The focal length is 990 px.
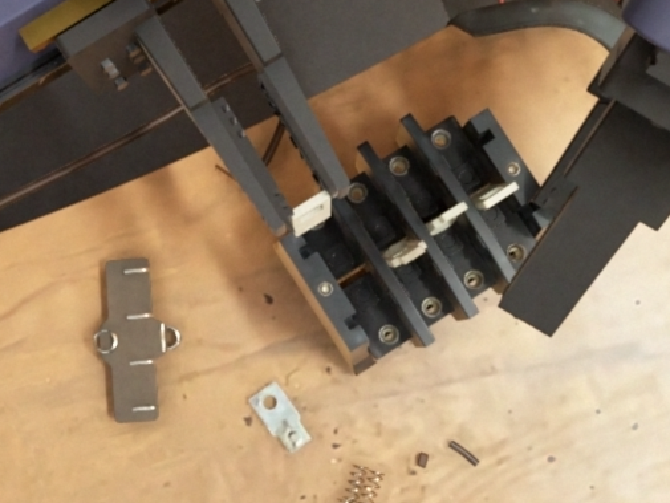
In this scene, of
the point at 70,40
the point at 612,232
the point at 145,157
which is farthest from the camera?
the point at 145,157

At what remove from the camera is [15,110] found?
67.6 cm

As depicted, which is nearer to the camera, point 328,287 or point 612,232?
point 612,232

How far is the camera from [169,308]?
37.7cm

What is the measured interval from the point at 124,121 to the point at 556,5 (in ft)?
1.18

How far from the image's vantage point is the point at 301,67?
683 millimetres

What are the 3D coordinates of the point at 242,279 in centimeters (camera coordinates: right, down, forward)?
(-3.6, 1.1, 37.9)

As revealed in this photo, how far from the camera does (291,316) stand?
378 millimetres

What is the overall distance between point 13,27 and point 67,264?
0.456ft

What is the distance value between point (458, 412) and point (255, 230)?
0.340 ft

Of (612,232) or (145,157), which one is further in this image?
(145,157)

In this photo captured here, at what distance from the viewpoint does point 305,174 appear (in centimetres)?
38.6

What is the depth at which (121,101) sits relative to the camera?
0.68m

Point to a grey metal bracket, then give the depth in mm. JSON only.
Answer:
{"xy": [118, 344], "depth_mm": 367}

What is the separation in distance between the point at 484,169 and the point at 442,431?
10.1 cm

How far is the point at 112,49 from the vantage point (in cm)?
26.8

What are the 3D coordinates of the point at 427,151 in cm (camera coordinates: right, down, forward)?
(3.0, -3.2, 32.9)

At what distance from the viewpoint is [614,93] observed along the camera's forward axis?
20.3cm
